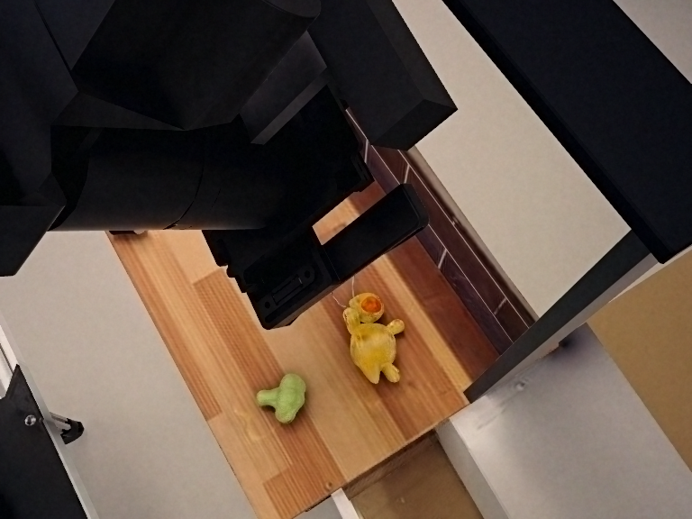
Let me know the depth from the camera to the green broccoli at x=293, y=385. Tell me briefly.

It's 558 mm away.

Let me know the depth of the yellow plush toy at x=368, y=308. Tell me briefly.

It's 573 mm away.

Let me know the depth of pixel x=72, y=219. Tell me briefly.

It's 221 mm away.

